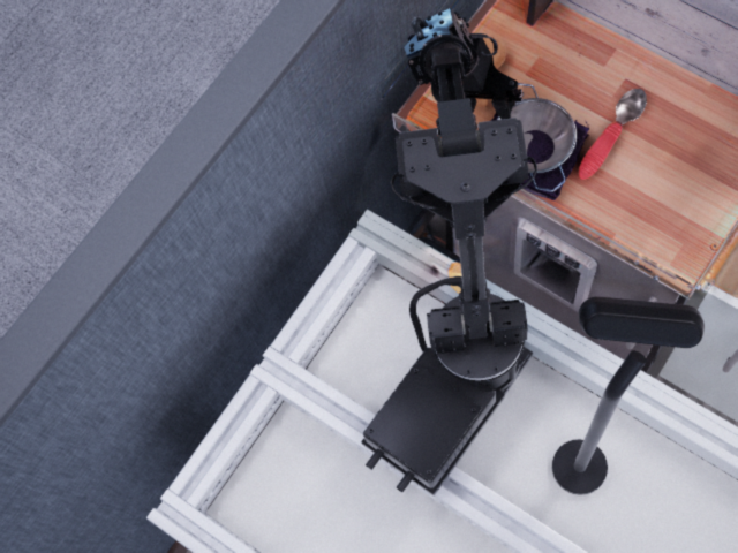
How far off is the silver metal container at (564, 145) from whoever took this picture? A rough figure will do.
1.2 m.

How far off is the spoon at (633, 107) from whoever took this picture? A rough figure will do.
1.2 m.

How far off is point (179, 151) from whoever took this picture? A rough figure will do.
1.1 m.

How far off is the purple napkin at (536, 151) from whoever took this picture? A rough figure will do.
1.2 m.

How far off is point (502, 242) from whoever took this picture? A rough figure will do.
1.5 m.

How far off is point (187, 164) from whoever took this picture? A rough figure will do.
1.1 m.

